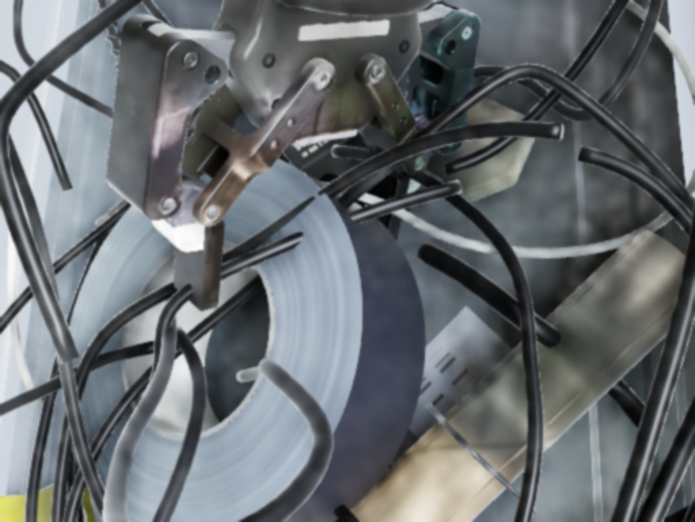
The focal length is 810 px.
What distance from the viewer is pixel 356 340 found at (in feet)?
0.905

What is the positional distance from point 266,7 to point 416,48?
73mm

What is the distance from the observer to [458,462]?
1.007ft

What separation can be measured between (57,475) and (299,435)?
0.114m

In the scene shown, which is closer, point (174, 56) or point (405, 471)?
point (174, 56)

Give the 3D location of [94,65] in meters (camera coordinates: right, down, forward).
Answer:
(-0.142, -0.109, 0.453)

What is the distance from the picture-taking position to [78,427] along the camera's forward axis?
0.304 meters

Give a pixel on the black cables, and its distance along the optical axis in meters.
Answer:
[359, 171], 0.296 meters

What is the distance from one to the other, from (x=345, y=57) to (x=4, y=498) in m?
0.272

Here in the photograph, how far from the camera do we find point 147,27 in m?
0.245

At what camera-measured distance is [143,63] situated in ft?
0.790

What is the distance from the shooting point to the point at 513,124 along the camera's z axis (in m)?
0.268

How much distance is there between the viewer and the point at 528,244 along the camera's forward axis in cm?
36.0

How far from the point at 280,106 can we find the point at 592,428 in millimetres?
184

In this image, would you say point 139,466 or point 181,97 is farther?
point 139,466

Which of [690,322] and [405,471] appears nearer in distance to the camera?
[690,322]

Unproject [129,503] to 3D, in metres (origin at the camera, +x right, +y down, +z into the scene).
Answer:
(-0.084, 0.094, 0.313)

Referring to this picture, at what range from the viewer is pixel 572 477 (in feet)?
1.080
